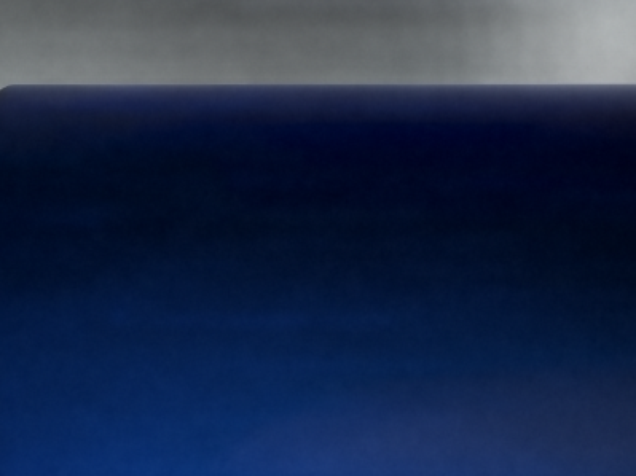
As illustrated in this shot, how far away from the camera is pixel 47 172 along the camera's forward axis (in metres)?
0.09

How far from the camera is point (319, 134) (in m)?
0.09

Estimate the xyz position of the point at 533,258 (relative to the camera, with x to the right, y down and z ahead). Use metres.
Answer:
(0.014, 0.001, 0.084)

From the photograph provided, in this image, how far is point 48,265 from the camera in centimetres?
8.3

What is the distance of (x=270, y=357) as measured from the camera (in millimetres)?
83

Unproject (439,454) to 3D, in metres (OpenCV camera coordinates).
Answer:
(0.008, 0.014, 0.086)

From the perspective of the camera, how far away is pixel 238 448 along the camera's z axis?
85mm

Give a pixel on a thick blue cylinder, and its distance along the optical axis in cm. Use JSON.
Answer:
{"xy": [574, 244], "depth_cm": 8.4}

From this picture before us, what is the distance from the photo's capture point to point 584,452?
86 mm

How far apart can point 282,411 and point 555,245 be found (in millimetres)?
20

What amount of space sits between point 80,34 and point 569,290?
0.06 m

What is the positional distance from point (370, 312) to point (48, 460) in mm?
23

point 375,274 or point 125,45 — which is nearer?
point 375,274

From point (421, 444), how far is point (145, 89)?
0.03 metres

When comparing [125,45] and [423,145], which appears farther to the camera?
[125,45]

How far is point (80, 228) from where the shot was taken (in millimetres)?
83

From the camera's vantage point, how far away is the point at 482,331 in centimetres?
8.3
